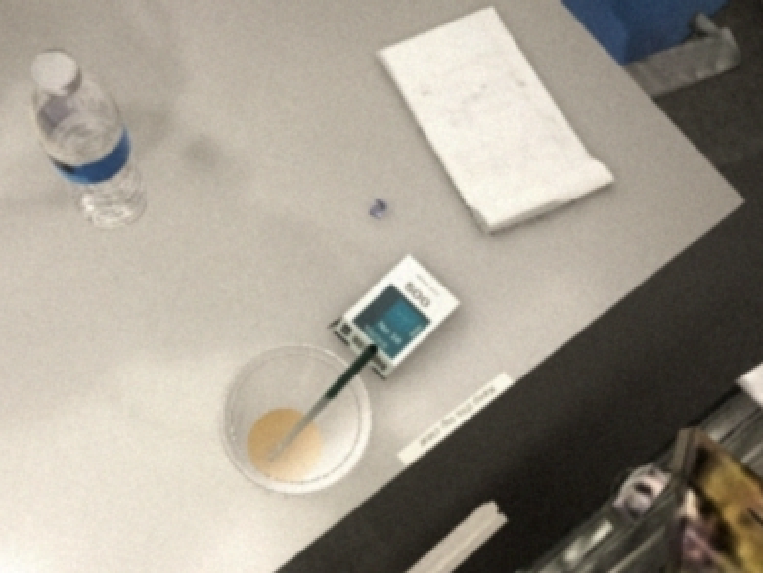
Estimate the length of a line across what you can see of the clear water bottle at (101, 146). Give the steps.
Actual size ≈ 6.0 cm
Endpoints: (52, 166), (129, 136)
Apparent size = √((129 - 52)² + (166 - 136)²) = 83 px
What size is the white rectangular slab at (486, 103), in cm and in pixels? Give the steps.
Actual size ≈ 21.7 cm
Endpoints: (440, 26), (551, 211)
Apparent size = √((551 - 440)² + (211 - 26)²) = 216 px
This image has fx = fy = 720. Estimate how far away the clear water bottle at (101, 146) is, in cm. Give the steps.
Distance from the camera = focal length · actual size / apparent size = 720 · 6.0 / 83 = 52.0 cm
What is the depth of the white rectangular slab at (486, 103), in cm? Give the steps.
Distance from the camera = focal length · actual size / apparent size = 720 · 21.7 / 216 = 72.3 cm
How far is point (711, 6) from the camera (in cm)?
78.3
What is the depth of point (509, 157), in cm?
68.2
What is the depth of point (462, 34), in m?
0.71
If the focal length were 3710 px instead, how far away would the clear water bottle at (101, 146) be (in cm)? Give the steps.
Distance from the camera = focal length · actual size / apparent size = 3710 · 6.0 / 83 = 268.2 cm
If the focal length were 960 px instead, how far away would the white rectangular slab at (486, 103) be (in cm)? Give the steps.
Distance from the camera = focal length · actual size / apparent size = 960 · 21.7 / 216 = 96.4 cm
